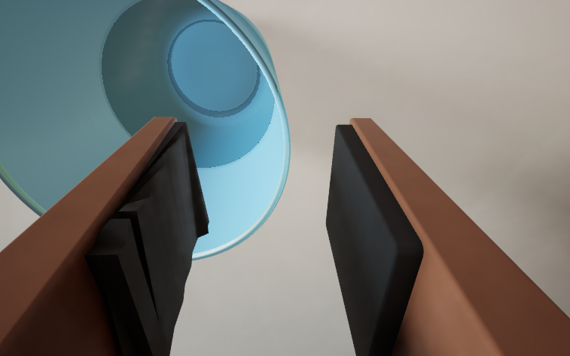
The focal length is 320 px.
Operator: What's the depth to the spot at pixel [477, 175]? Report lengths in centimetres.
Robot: 16.9
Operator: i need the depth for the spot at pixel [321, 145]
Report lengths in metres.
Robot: 0.165
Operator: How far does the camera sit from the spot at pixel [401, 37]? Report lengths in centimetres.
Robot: 13.7
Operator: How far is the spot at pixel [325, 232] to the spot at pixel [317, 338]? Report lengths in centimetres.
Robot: 10.6
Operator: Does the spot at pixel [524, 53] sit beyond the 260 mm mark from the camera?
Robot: No.
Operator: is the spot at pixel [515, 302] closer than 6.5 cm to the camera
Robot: Yes.
